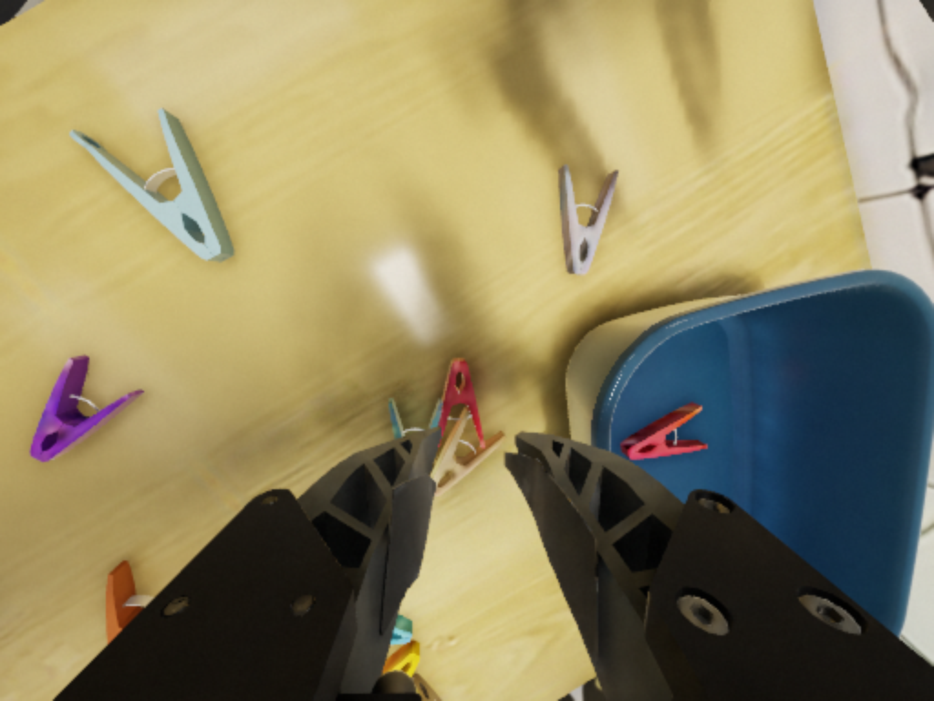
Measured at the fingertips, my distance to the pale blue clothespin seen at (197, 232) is 164 mm.
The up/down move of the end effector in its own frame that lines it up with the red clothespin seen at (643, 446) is 40 mm down.
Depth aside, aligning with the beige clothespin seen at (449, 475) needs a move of 14 mm to the left and 53 mm down.
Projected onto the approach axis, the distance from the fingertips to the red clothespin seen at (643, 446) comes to 72 mm.
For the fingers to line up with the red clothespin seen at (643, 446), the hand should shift 107 mm to the right.
